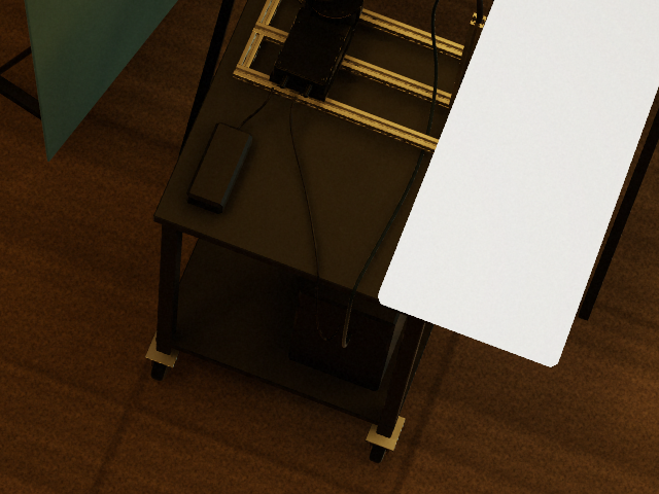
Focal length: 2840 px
What depth does the camera see the power supply brick at pixel (235, 146) at?

approximately 451cm

How far off is the surface at (142, 297) from whoever took this picture?

approximately 520cm

Estimate the real-world distance between the surface at (27, 469) and the power supply brick at pixel (235, 146).

approximately 88cm

